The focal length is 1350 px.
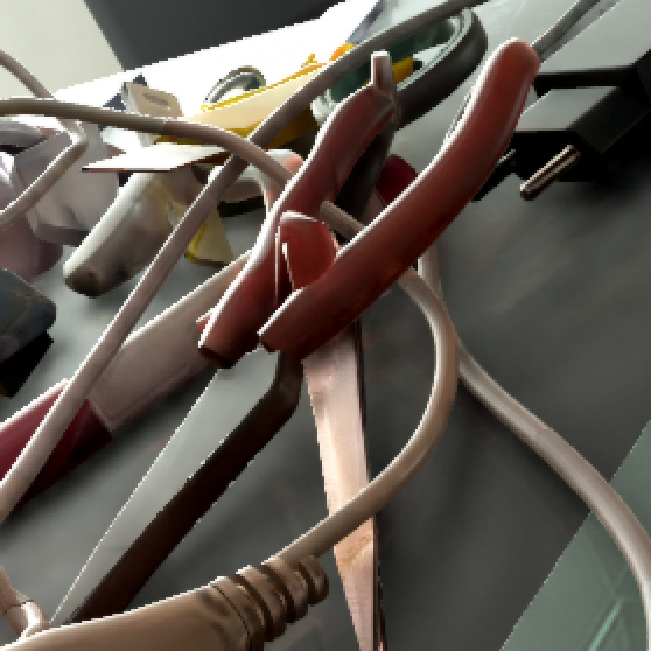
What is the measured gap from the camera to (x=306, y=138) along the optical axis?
1.306ft

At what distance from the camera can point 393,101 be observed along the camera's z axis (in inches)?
12.04

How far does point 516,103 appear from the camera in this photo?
0.875 feet

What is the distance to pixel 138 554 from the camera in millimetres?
238

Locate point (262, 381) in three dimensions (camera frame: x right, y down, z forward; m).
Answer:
(-0.011, 0.010, 0.248)

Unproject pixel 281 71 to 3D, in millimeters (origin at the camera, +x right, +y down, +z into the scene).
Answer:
(-16, -94, 508)

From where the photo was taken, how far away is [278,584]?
0.20 meters

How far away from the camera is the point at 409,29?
1.138 feet

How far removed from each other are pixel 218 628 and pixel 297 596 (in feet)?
0.04

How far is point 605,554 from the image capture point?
19.1 centimetres

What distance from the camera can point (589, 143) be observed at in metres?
0.29

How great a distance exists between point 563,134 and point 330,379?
8.4cm
